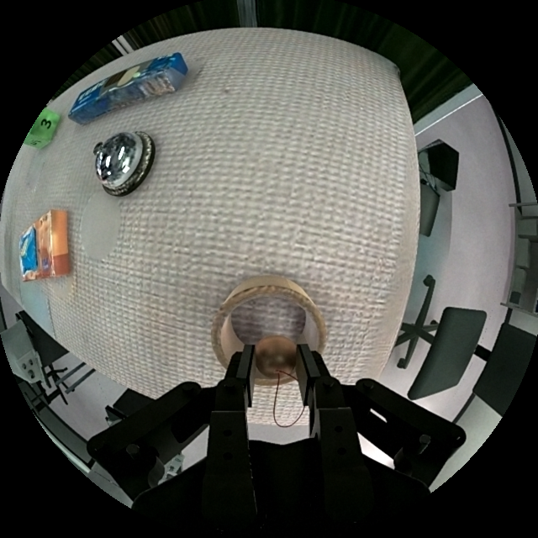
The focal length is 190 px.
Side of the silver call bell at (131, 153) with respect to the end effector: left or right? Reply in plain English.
That's left.
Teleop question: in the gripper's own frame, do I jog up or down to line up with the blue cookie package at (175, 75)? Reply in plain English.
It's up.
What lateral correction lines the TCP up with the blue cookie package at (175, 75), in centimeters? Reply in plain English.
12.0 cm to the left, more or less.
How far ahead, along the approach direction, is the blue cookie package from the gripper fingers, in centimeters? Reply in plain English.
It's 5.1 cm.
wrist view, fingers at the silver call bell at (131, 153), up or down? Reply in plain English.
Nudge it up.
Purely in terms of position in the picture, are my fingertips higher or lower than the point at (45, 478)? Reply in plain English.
In the picture, the fingertips appear higher than the point at (45, 478).
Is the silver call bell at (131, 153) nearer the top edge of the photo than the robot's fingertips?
Yes.
